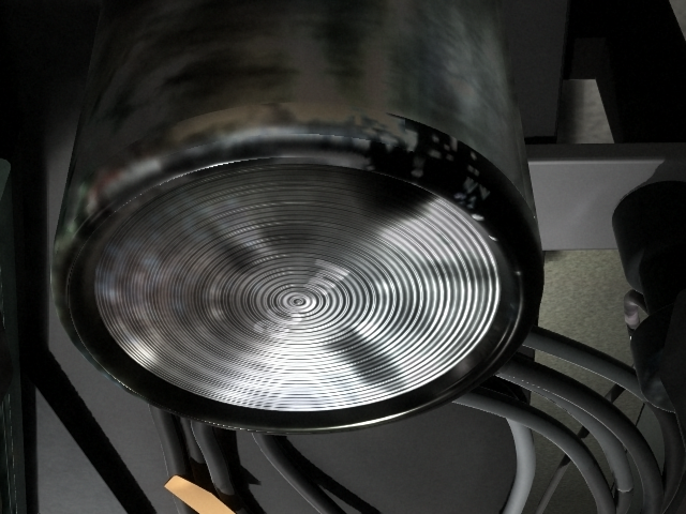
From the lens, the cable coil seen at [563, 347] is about 0.24 meters away.
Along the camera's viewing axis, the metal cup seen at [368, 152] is 0.09 meters out.
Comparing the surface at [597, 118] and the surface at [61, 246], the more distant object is the surface at [597, 118].
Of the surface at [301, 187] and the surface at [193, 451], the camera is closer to the surface at [301, 187].
